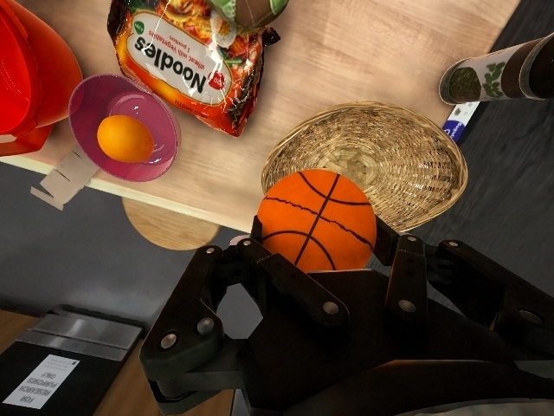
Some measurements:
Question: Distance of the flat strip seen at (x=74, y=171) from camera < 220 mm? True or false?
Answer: false

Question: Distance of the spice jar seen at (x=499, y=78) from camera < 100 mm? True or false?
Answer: false

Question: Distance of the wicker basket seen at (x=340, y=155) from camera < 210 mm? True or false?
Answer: false

